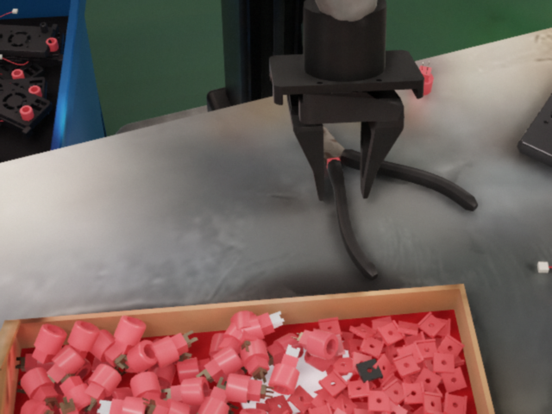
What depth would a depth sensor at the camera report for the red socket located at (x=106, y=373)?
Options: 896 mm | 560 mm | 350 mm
560 mm
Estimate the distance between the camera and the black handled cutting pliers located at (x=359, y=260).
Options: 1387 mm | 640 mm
640 mm
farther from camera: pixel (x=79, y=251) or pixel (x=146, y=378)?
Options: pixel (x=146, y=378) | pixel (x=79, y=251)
pixel (x=79, y=251)
